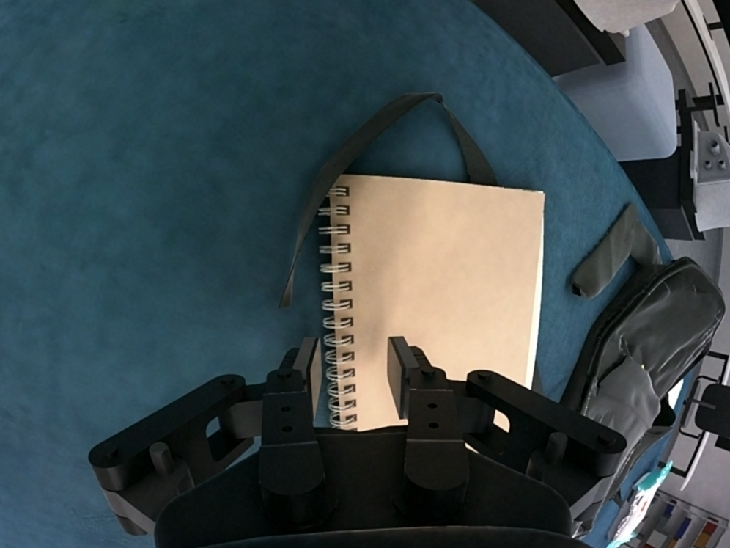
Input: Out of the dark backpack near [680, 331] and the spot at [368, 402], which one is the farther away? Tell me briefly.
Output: Farther: the dark backpack near [680, 331]
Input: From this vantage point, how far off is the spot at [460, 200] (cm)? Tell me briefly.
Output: 18.2 centimeters from the camera.
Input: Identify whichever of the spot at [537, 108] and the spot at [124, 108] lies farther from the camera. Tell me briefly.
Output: I'd go with the spot at [537, 108].
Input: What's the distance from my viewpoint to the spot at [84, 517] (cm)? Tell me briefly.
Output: Depth: 11.9 centimeters.
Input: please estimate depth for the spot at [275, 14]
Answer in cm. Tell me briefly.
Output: About 14.0 centimeters.
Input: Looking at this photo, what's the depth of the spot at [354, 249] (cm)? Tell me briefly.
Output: Its depth is about 16.2 centimeters.
